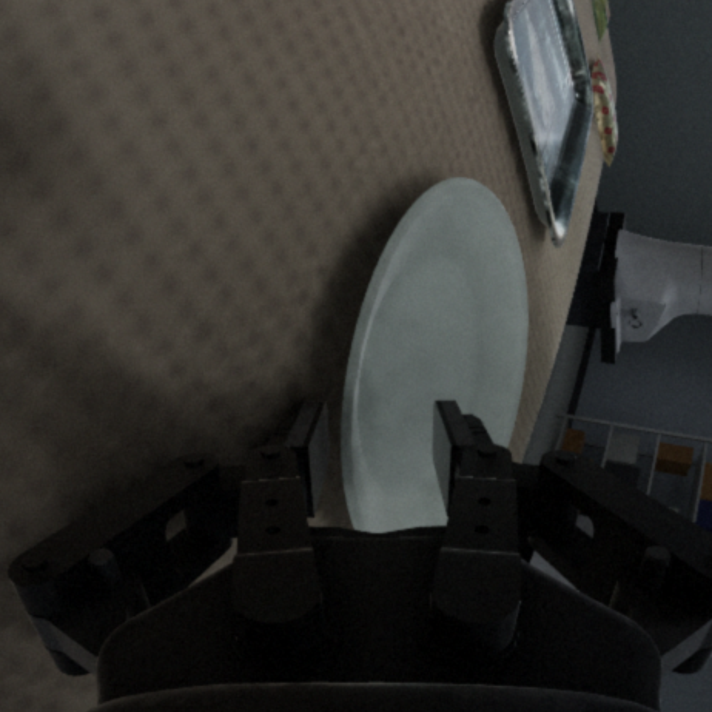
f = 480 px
- how far away is the gold packet at [606, 141] from the metal tray at [537, 42]
Round it.
- About 33 cm
- i need the depth for the spot at [500, 336]
Round it.
- About 27 cm
- Taking the spot at [387, 580] as the reference, how far behind it is the metal tray at [537, 42] in depth? Round it.
- About 24 cm
- I want to know how far the gold packet at [606, 141] is from the camera. Round it.
- About 57 cm
- The spot at [500, 336] from the spot at [370, 504], distance? Round it.
- About 14 cm
- ok so the spot at [370, 504] and the spot at [688, 583], which one is further away from the camera in this shot
- The spot at [370, 504]
- How much more distant than the spot at [607, 521] is the spot at [202, 406]? Round it.
- About 4 cm
- Please report the distance between the lens and the spot at [102, 279]. Round it.
- About 10 cm
